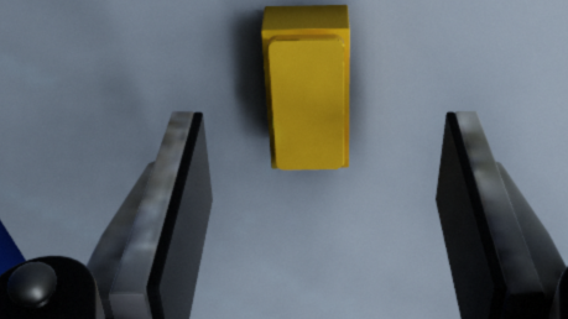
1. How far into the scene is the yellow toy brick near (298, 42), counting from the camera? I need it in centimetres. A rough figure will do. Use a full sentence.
The distance from the camera to the yellow toy brick near (298, 42) is 12cm.
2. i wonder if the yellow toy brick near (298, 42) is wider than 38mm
No.
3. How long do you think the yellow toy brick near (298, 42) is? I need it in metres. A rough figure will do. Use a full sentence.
The actual length of the yellow toy brick near (298, 42) is close to 0.03m.
